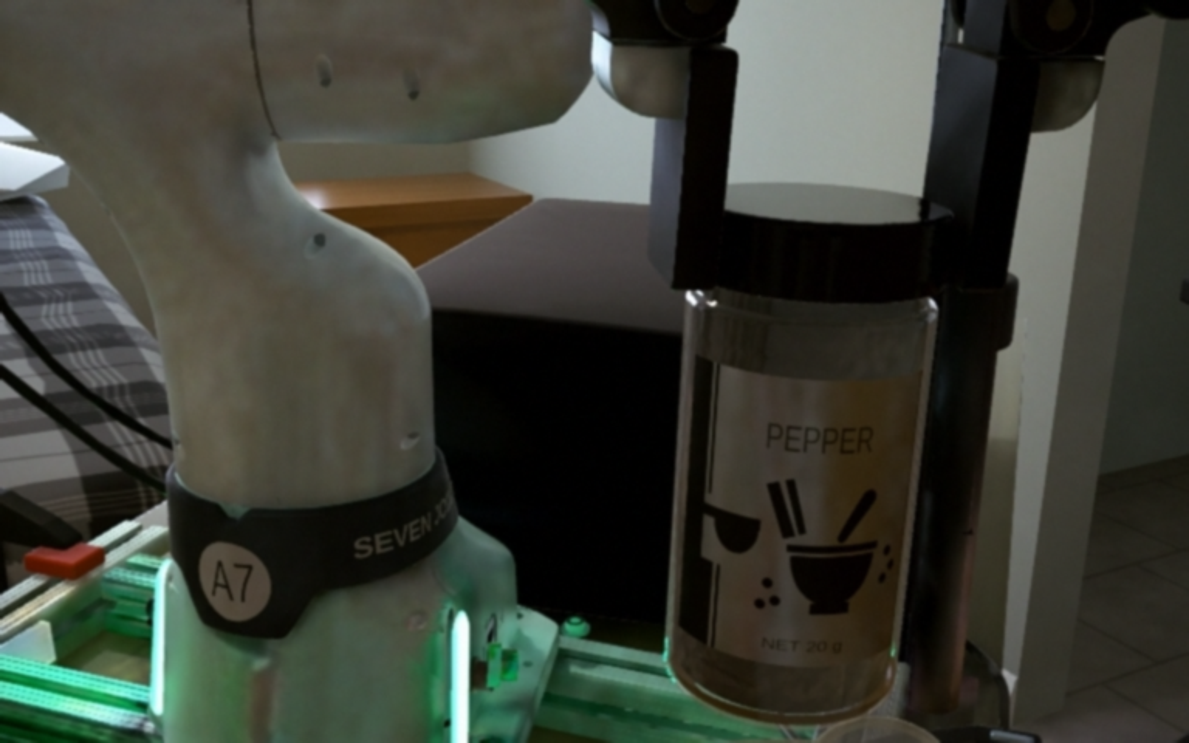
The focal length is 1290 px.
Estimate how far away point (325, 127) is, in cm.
49.2
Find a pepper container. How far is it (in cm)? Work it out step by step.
Position in the image: (751, 506)
Edge pixels: (673, 502), (914, 516)
Size in pixels = sqrt((914 - 673)^2 + (516 - 502)^2) = 241 px
Actual size ≈ 4.2 cm
Distance = focal length * actual size / size in pixels = 1290 * 4.2 / 241 = 22.5 cm
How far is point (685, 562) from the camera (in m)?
0.228
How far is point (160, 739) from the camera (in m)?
0.622
